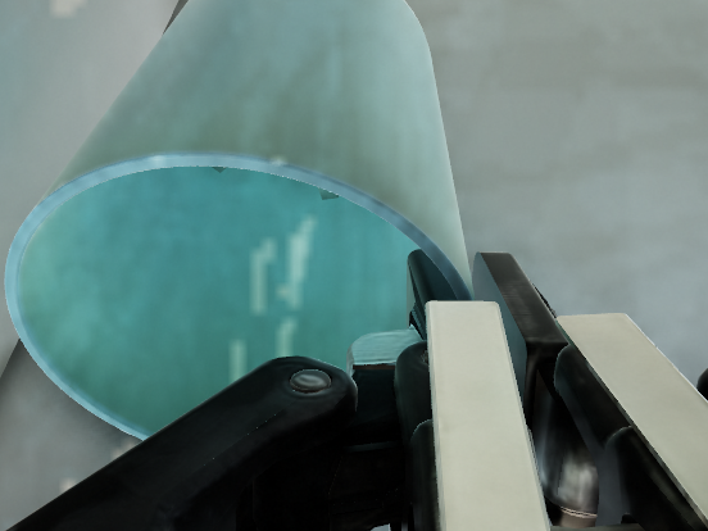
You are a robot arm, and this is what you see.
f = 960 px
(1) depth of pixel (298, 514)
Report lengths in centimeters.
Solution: 12.2
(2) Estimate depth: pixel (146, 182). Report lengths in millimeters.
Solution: 196
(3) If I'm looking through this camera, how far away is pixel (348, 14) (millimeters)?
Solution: 171
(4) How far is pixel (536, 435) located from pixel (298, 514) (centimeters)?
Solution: 3.8
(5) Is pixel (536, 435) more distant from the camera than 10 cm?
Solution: Yes.
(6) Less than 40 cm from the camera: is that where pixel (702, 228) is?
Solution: Yes.
